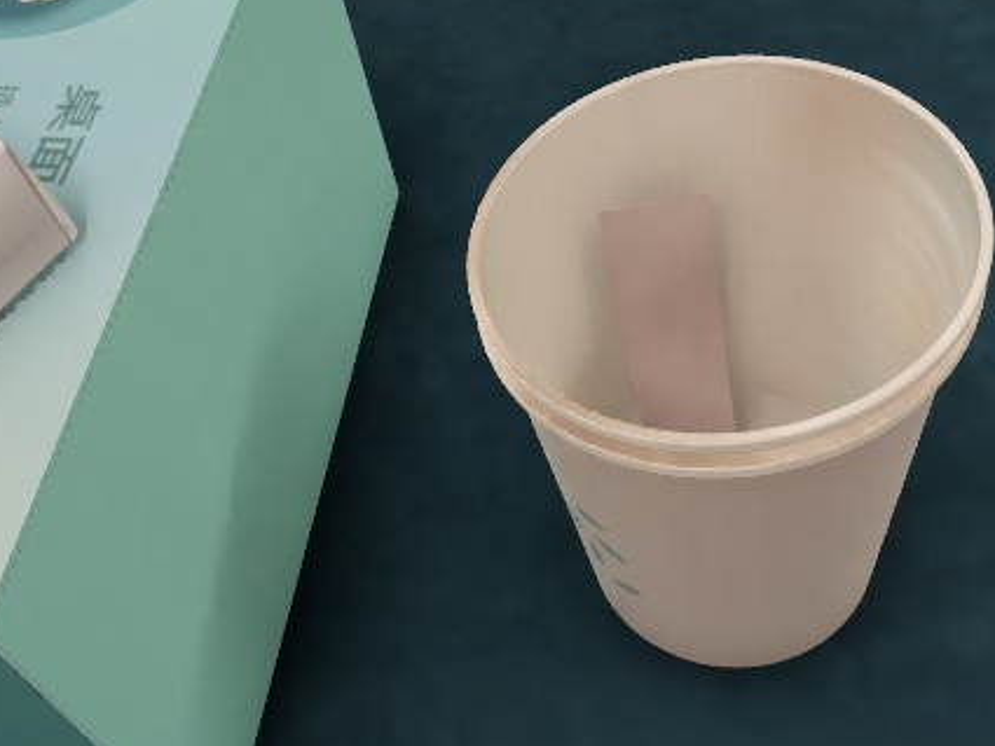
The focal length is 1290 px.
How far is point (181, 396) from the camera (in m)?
0.207
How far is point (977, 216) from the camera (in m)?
0.173
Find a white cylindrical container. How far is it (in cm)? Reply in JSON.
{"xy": [839, 394], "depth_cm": 23.8}
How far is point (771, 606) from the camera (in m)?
0.208
